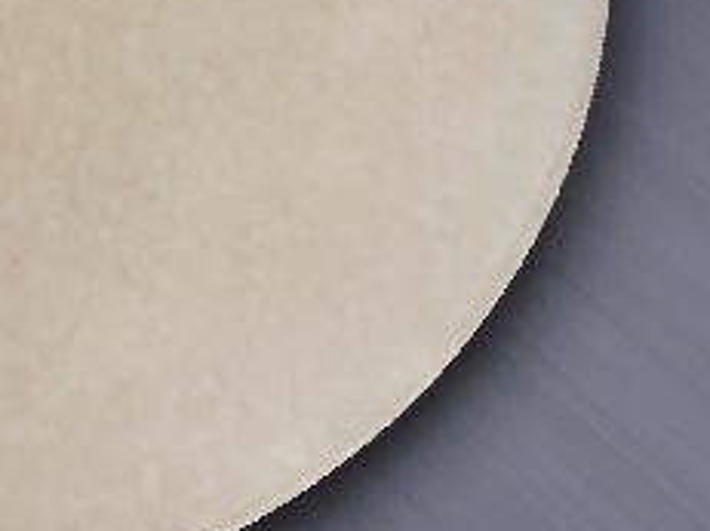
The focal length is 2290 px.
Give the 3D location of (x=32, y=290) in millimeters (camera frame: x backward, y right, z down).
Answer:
(-282, -40, 3)

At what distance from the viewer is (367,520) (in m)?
0.285

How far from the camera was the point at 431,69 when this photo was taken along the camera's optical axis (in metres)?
0.293

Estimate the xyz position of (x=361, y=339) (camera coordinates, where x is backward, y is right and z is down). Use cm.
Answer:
(-28.1, 0.1, 0.9)

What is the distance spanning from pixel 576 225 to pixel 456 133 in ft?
0.068

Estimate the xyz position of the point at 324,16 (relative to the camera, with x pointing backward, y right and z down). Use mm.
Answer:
(-294, -4, -32)

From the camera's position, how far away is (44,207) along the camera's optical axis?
28.6cm

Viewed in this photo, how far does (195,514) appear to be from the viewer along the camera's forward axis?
274mm

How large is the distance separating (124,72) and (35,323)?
35mm

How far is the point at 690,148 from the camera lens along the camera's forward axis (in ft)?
0.987

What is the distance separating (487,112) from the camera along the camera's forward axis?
11.45 inches

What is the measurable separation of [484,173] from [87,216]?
0.164ft

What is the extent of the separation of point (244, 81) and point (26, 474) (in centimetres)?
5.7

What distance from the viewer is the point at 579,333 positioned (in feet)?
0.960

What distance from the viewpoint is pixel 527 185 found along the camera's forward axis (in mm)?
288

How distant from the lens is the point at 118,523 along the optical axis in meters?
0.274
